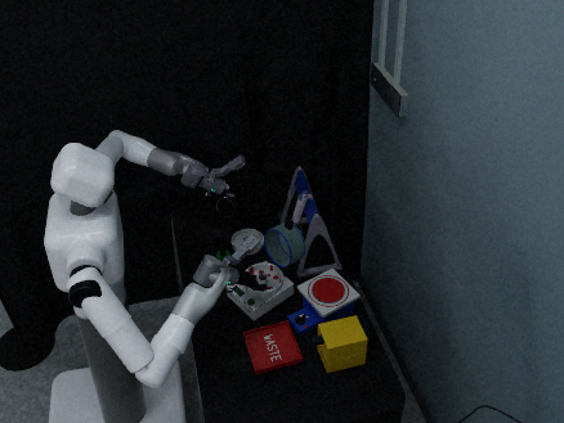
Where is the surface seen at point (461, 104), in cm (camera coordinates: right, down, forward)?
(51.3, -30.6, 170.1)

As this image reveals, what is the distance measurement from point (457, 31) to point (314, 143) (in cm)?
90.4

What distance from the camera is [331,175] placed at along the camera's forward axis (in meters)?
2.447

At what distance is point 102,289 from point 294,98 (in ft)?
3.938

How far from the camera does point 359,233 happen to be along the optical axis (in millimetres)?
2884

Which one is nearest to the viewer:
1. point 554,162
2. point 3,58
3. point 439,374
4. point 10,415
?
point 554,162

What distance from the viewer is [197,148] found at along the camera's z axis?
98.46 inches

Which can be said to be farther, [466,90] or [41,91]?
[41,91]

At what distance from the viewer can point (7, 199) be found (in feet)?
7.904

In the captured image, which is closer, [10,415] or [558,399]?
[558,399]

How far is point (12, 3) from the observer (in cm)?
188.8

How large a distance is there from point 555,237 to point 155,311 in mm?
2108

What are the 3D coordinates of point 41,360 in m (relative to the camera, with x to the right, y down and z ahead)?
(-1.136, 0.705, 2.802)

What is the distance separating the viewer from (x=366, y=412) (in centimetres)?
176.9

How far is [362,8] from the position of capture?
86.06 inches

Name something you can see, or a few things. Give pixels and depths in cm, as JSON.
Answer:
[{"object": "hot plate", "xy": [301, 316], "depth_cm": 198.2}, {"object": "lab equipment", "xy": [289, 238], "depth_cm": 199.5}, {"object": "wafer", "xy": [329, 293], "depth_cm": 197.9}, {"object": "yellow box", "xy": [336, 336], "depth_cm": 182.2}, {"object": "waste tray", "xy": [272, 355], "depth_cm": 191.7}]

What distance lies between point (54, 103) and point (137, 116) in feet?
1.007

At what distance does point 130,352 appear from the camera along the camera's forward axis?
5.139 ft
